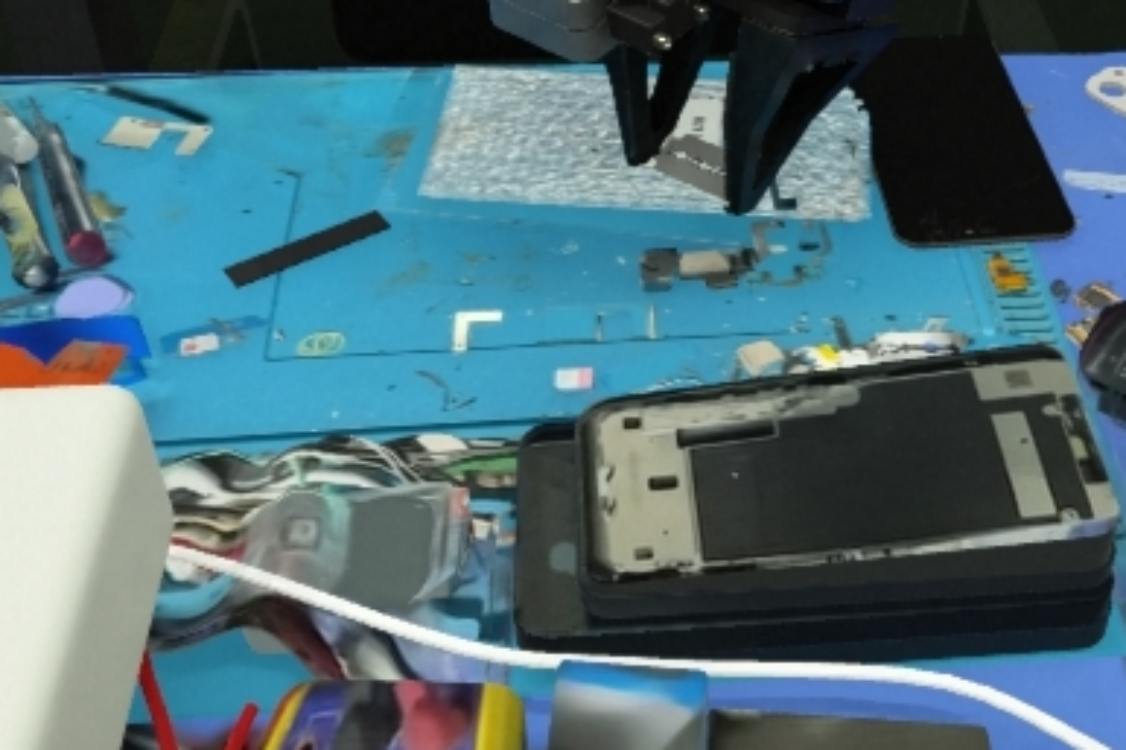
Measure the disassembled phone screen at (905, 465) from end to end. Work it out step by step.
Real size: about 14.9 cm
Edge pixels: (581, 481), (1102, 456)
Apparent size = sqrt((1102 - 581)^2 + (481 - 456)^2) = 522 px
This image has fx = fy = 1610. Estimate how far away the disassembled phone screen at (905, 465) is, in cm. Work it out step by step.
Depth = focal length * real size / apparent size = 1610 * 14.9 / 522 = 46.0 cm
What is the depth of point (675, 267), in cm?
58.7
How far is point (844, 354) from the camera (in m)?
0.56
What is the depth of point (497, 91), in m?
0.67
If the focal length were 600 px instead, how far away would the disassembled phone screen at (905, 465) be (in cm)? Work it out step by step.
Depth = focal length * real size / apparent size = 600 * 14.9 / 522 = 17.1 cm
